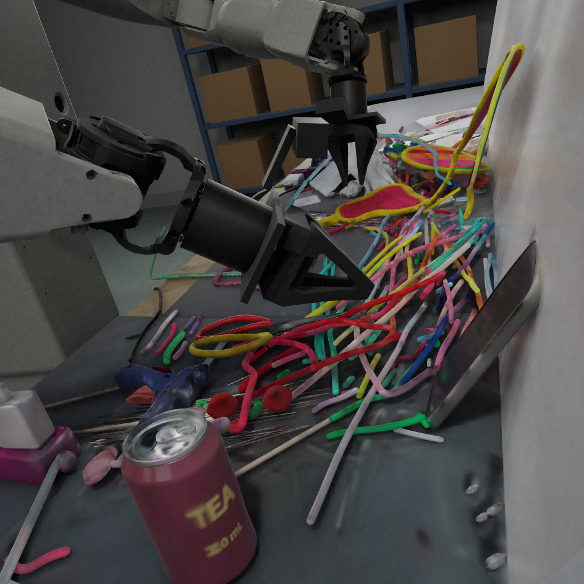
1. How much further away from here is the black rectangular slab near (474, 340) than the red can near (160, 479)? Tell me briefly.
4.3 in, approximately.
2. Tell me the distance from the camera to the white charger plug near (10, 424). Tell me briefly.
Looks like 18.4 in.
3. What's the camera's distance to point (267, 212)? Tell me briefly.
Approximately 15.5 in.
4. distance from camera to point (256, 540)? Tell me briefly.
Close to 14.6 in.
5. Where along the depth axis is point (334, 107), counting from the camera? Tell me briefly.
28.8 in, roughly.
6. Depth order question: does point (518, 269) come after point (332, 310) going away from the camera?
No.
7. What depth does the camera see point (24, 279) at? Tell me briefly.
About 29.9 in.
8. Report the depth value at point (233, 424). Tell me briefly.
18.8 in or so.
